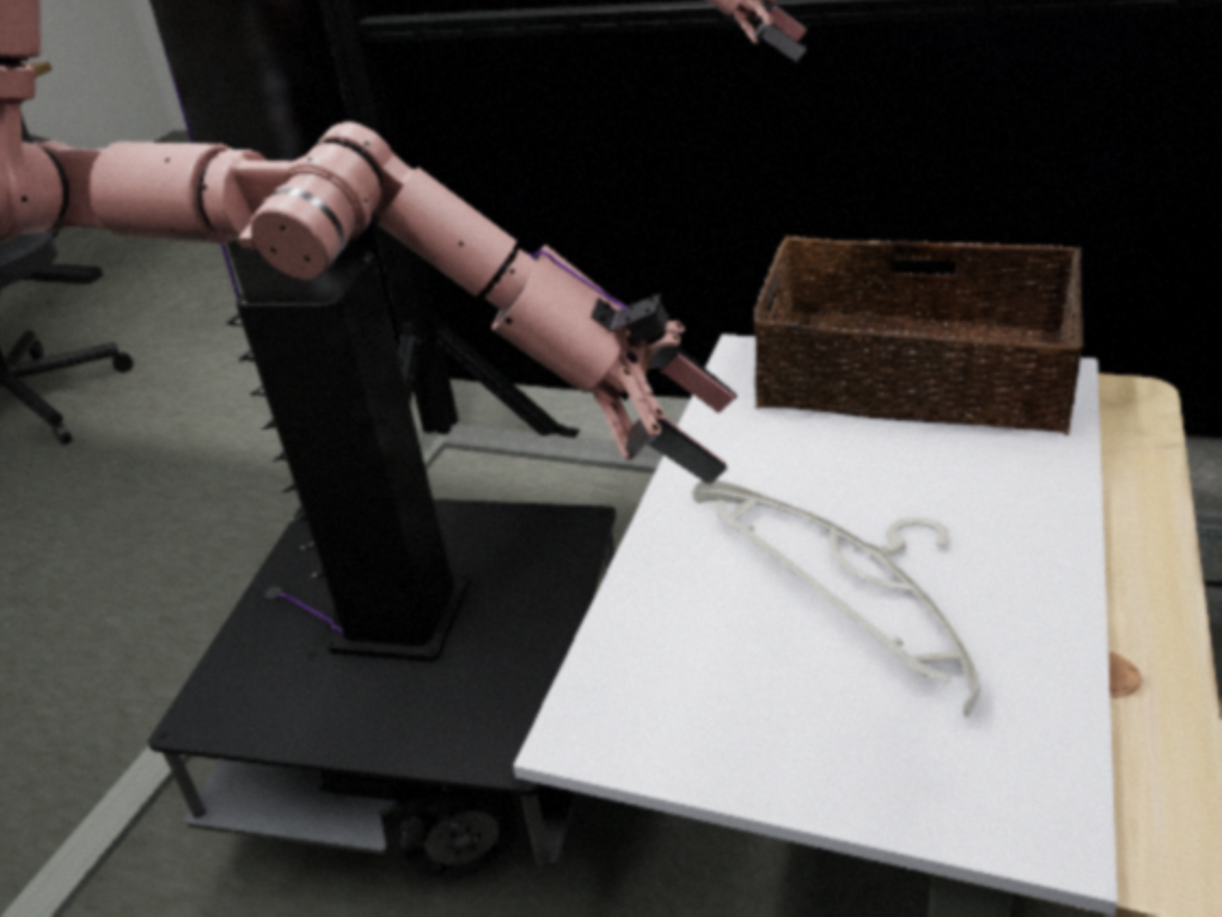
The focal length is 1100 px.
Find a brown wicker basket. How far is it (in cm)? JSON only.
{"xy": [947, 384], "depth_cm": 132.9}
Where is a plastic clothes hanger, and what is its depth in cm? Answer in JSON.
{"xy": [731, 495], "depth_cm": 128.5}
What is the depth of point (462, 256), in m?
0.746
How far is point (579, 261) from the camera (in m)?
2.563
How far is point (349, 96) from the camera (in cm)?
222.9
